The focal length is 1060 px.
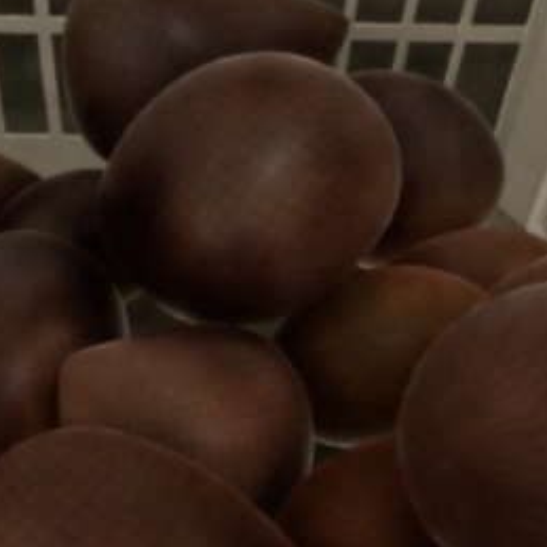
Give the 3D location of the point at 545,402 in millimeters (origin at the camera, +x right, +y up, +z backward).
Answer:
(30, -14, -118)

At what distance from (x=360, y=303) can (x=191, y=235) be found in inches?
1.48

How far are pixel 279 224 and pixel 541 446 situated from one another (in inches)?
3.09

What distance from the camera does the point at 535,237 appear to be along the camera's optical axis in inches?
9.27

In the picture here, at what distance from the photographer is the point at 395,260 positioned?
23.5 cm

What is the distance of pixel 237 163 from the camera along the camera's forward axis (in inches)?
7.23

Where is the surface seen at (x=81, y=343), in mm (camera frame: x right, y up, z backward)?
(-35, -13, -191)

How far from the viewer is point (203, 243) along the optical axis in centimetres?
18.3

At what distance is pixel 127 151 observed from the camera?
0.199m

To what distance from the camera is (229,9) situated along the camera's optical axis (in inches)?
9.00

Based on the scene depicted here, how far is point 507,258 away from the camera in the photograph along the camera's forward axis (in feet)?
0.749

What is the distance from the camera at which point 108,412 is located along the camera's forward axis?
0.556ft

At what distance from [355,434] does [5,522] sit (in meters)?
0.087

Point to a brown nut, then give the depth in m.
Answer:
(254,134), 0.185 m
